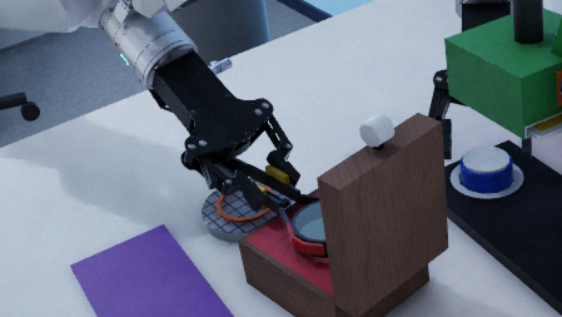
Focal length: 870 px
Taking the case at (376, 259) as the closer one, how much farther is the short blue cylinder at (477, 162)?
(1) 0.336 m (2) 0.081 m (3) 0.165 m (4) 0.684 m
(3)
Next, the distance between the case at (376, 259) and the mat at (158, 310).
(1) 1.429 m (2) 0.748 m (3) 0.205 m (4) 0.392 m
(3)
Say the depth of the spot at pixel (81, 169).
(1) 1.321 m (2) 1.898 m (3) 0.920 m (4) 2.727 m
(3)
